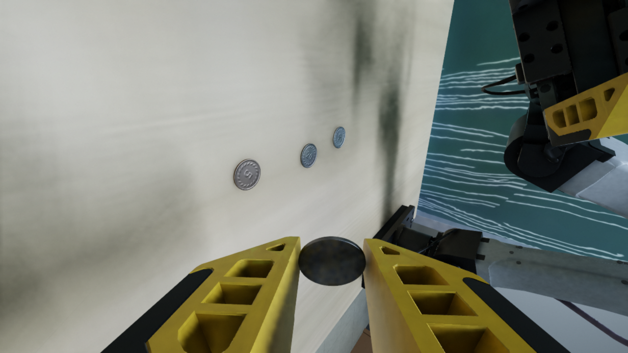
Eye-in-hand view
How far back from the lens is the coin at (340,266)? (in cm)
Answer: approx. 9 centimeters
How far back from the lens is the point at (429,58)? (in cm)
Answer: approx. 46 centimeters
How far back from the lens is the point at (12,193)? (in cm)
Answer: approx. 10 centimeters
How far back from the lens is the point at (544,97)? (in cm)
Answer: approx. 18 centimeters
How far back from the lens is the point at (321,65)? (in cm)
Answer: approx. 23 centimeters
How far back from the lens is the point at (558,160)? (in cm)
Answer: approx. 24 centimeters
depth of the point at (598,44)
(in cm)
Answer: approx. 16 centimeters
